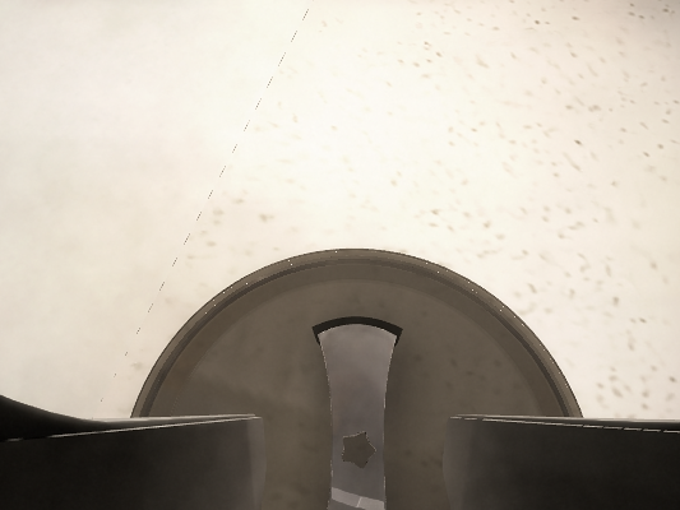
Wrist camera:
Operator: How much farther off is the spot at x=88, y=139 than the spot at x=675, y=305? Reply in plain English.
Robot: The spot at x=88, y=139 sits deeper in the scene than the spot at x=675, y=305, by 2.5 cm.
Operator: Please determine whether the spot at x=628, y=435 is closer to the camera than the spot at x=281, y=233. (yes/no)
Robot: yes
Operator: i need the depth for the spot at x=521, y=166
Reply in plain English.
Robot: The distance from the camera to the spot at x=521, y=166 is 17.9 cm.
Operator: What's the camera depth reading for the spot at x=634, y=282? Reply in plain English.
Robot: The distance from the camera to the spot at x=634, y=282 is 16.1 cm.
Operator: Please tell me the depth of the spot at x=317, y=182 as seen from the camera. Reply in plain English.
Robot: The z-distance from the camera to the spot at x=317, y=182 is 17.6 cm.
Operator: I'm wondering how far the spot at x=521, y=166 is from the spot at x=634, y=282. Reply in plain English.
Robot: The direct distance between the spot at x=634, y=282 and the spot at x=521, y=166 works out to 4.7 cm.
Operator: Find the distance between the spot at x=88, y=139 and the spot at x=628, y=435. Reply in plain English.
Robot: The distance from the spot at x=88, y=139 to the spot at x=628, y=435 is 18.2 cm.
